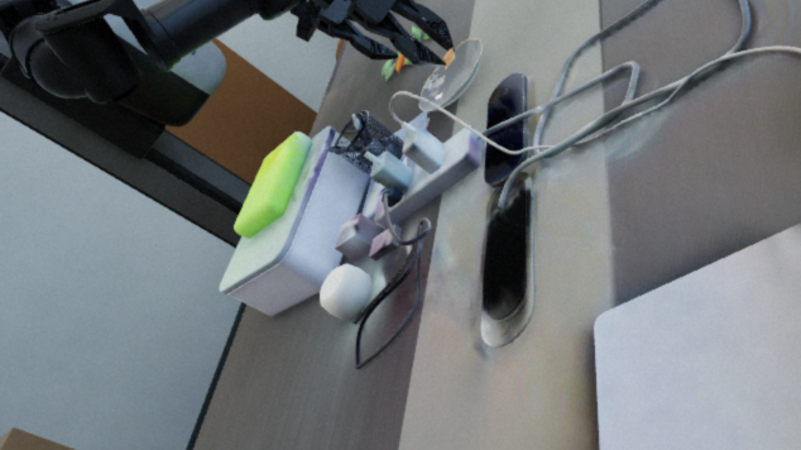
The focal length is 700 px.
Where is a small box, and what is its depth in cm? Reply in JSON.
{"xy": [361, 238], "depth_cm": 109.7}
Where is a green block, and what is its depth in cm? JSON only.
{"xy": [284, 161], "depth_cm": 122.8}
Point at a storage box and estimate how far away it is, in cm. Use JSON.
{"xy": [252, 252], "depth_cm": 120.8}
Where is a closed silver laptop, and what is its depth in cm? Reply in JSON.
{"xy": [767, 374], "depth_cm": 49.2}
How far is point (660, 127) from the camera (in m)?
0.751
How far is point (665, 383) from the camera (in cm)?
55.1
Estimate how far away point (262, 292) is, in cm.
120.2
